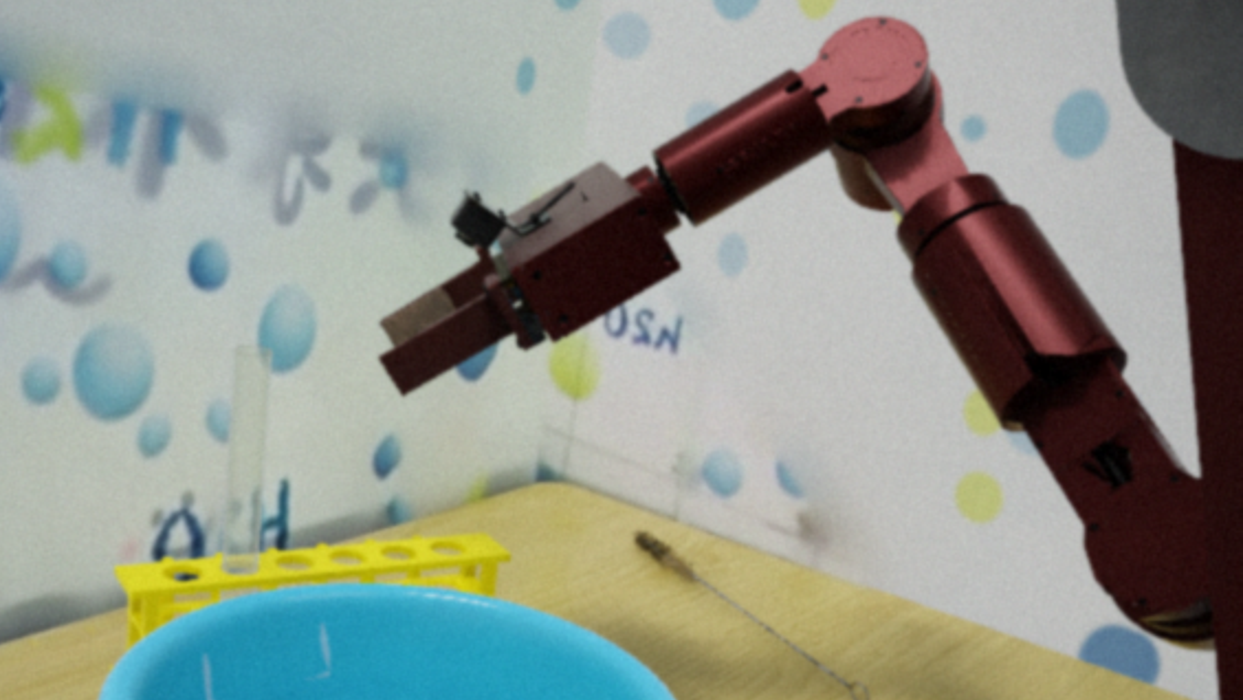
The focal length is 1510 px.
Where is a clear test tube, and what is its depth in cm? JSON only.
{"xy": [238, 505], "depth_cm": 80.7}
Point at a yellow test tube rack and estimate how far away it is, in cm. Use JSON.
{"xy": [150, 588], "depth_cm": 78.8}
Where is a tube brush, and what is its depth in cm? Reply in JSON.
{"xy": [645, 547], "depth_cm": 114.5}
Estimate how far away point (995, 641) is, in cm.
106.4
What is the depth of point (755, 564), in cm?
115.6
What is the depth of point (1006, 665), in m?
1.025
